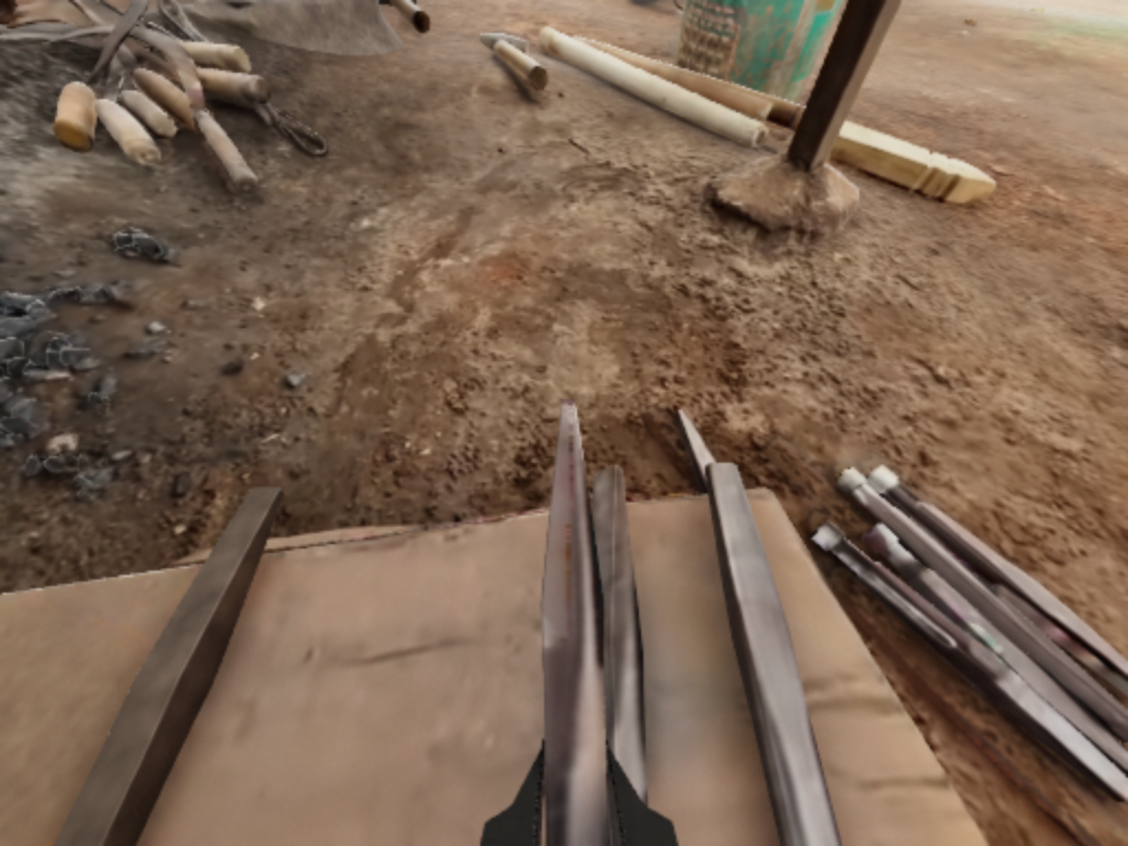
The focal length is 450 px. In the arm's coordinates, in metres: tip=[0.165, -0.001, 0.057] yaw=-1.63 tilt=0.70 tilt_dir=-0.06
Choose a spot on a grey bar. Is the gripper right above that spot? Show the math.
Grey bar: at (203, 646)
Where the gripper would land: (573, 752)
Error right in the picture: about -0.143 m
Error up in the picture: about 0.033 m
Picture right, in the arm's axes = (cos(yaw), sin(yaw)) = (cos(-1.63), sin(-1.63)) = (-0.059, -0.998)
Picture up, in the arm's axes = (-sin(yaw), cos(yaw)) = (0.998, -0.059)
Move = error right * picture right + error up * picture up = -0.143 * (-0.059, -0.998) + 0.033 * (0.998, -0.059) = (0.041, 0.141) m
Target = tip + move = (0.165, -0.001) + (0.041, 0.141) = (0.206, 0.140) m
Distance to move = sqrt(0.041^2 + 0.141^2) = 0.147 m
Lined up (within 0.02 m)? 0.147 >= 0.02, so no
